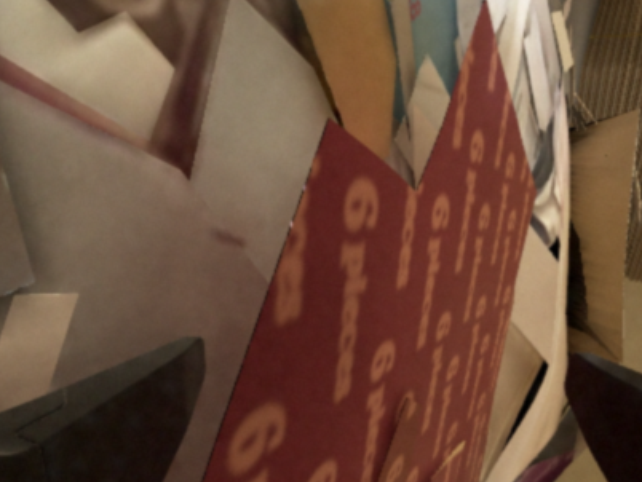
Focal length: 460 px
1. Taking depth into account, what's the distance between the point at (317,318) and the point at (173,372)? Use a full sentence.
The vector from the point at (317,318) to the point at (173,372) has a length of 3.2 cm.
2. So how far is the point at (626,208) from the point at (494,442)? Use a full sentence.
Measured in 3D, the distance from the point at (626,208) to the point at (494,442) is 38.1 cm.
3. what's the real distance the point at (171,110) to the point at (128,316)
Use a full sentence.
Taking depth into account, the point at (171,110) and the point at (128,316) are 7.8 cm apart.
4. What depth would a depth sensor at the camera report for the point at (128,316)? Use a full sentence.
The distance from the camera to the point at (128,316) is 13.0 cm.
